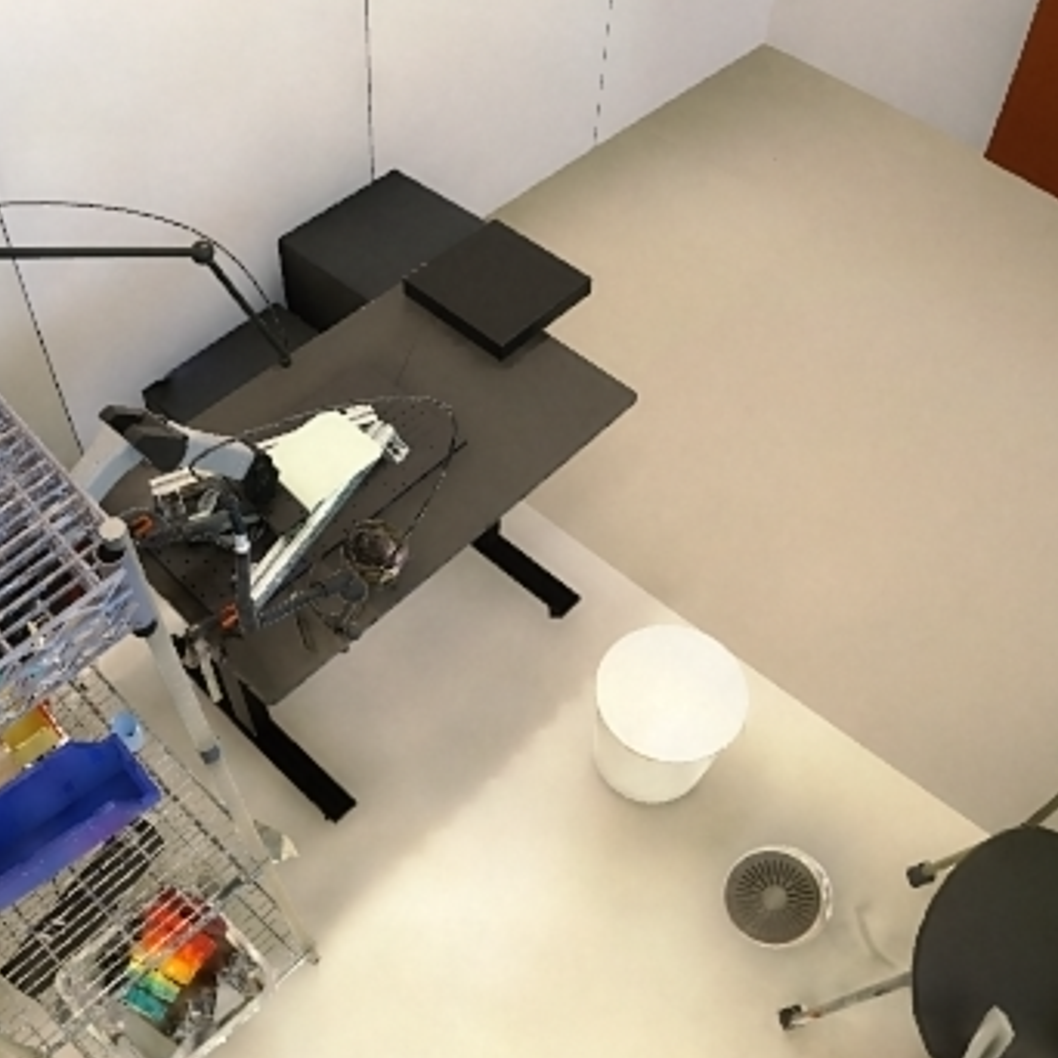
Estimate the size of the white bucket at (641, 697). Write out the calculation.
Physical size: about 31.7 cm
Opposite edges: (597, 713), (745, 713)
Size in pixels = 745 - 597 = 148 px
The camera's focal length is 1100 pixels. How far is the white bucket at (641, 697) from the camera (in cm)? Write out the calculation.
Distance = focal length * physical size / size in pixels = 1100 * 31.7 / 148 = 235.6 cm
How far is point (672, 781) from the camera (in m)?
2.285
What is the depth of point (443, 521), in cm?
203.7
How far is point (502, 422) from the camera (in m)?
2.219
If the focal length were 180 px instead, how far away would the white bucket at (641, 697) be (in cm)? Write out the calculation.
Distance = focal length * physical size / size in pixels = 180 * 31.7 / 148 = 38.6 cm
